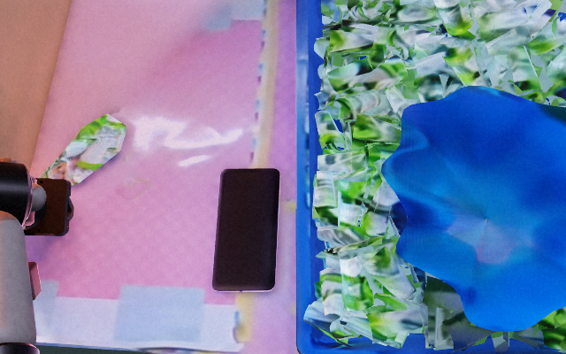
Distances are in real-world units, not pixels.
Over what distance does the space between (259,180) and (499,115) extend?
32.0cm

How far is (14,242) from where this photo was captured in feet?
1.738

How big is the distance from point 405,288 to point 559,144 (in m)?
0.221

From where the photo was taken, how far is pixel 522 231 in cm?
65.6

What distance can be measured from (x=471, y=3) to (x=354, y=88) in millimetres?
175

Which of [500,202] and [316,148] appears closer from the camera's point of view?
[500,202]

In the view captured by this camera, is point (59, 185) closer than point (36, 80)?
Yes

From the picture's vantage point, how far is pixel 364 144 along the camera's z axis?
29.81 inches

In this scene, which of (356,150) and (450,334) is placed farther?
(356,150)

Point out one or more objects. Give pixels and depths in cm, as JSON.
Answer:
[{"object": "green white scraps", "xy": [452, 12], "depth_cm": 73.6}, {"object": "black phone", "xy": [254, 255], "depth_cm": 78.4}]

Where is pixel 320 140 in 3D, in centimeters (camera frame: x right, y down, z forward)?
(4.7, -4.6, 76.5)

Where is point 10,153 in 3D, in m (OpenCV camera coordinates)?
(-0.359, -0.031, 0.805)

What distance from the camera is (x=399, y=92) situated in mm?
729

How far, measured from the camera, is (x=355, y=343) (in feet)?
2.256

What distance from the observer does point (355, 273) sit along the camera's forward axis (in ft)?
2.238

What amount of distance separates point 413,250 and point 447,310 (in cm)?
8.5

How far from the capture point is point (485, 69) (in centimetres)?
70.3

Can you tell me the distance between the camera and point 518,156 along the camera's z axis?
65.3 centimetres
